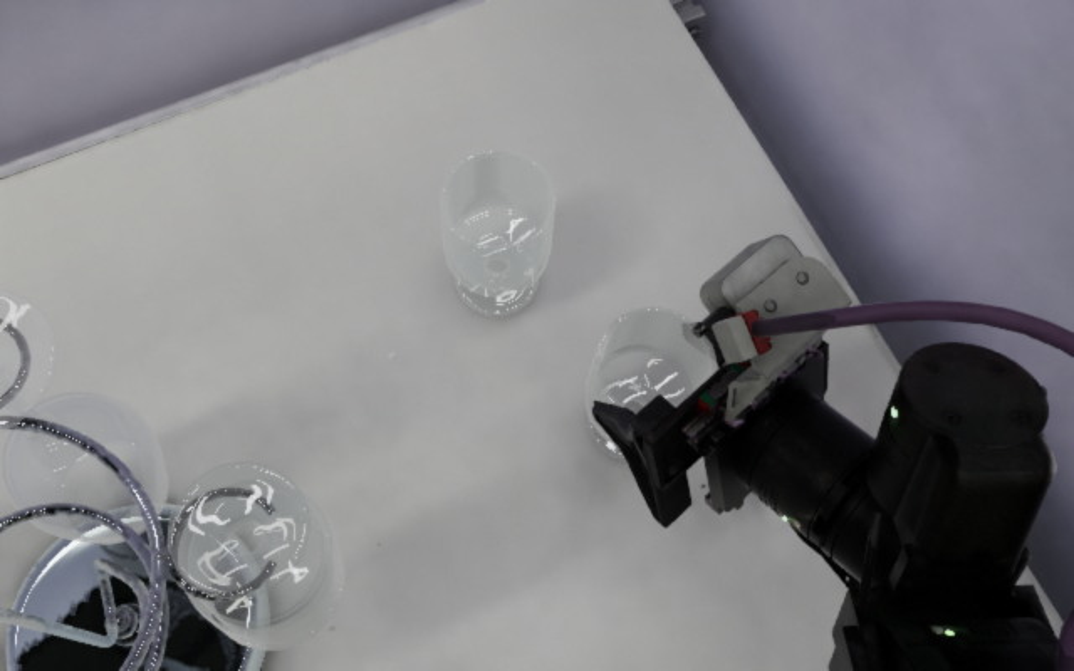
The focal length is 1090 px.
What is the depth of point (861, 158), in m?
0.74
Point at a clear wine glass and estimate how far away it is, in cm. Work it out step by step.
Position in the image: (500, 272)
Edge pixels: (443, 232), (552, 232)
Size in pixels = 552 - 443 = 109 px
Real size ~ 6.5 cm
Depth = focal length * real size / size in pixels = 1090 * 6.5 / 109 = 65.0 cm
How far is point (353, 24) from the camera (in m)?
0.81
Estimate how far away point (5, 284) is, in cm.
72.9
